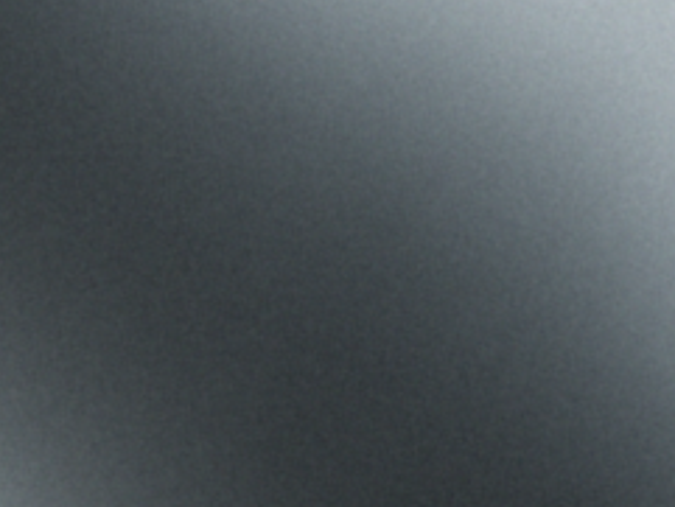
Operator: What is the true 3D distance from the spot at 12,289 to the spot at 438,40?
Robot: The distance is about 2.3cm.
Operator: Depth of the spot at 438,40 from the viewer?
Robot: 7.5cm.
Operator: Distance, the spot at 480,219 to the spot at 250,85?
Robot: My estimate is 1.3cm.
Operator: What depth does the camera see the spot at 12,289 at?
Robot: 7.4cm.
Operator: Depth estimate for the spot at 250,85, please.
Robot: Around 7.5cm.
